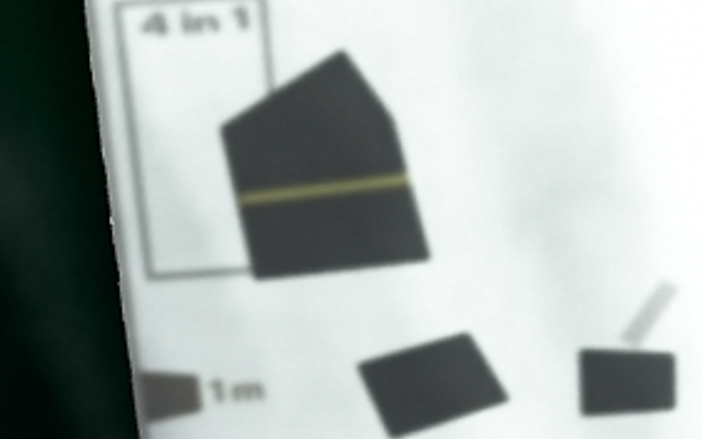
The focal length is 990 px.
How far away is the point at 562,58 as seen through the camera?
141 millimetres

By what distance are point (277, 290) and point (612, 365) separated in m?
0.05

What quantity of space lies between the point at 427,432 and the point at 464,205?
0.04 metres

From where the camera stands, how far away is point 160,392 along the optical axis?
0.505 ft

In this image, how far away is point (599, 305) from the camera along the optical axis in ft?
0.49

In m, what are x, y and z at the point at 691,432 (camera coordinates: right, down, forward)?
(0.053, 0.033, 0.154)

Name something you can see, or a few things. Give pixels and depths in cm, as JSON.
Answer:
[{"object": "white box", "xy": [407, 106], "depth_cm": 14.3}]

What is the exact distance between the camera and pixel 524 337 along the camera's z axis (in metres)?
0.15

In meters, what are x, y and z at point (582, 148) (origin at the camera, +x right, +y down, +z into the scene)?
(0.034, -0.010, 0.144)

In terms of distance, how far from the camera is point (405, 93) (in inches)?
5.61

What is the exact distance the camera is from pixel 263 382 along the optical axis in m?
0.15

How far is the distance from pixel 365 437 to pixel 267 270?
0.03m

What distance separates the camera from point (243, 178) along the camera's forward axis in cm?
14.6

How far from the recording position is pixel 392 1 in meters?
0.14
